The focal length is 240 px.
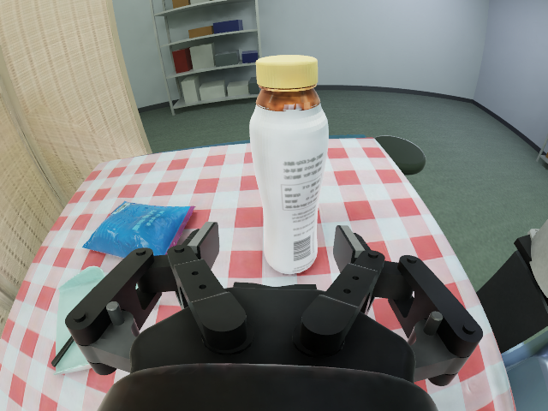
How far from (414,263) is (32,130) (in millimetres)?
939

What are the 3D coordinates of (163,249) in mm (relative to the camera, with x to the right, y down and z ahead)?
(-138, 55, 280)

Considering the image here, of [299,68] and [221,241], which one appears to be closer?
[299,68]

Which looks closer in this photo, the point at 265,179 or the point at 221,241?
the point at 265,179

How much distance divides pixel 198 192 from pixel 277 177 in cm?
25.3

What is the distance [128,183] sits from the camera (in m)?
0.427

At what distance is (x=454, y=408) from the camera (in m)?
0.129

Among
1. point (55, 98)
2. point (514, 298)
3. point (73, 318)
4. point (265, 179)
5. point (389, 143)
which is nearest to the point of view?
point (73, 318)

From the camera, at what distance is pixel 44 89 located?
46.5cm

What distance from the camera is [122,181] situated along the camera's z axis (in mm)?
434

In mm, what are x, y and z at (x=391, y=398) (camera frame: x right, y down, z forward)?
(15, 25, 22)

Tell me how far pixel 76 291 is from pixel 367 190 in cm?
47.2

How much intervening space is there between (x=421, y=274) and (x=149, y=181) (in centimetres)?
46.3

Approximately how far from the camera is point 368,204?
1.151ft

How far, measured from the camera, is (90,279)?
0.848ft

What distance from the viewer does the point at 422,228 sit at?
307 millimetres

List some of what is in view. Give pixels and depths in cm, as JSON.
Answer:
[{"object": "white bottle", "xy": [300, 162], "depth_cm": 16.7}]

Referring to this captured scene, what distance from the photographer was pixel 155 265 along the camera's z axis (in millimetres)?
100
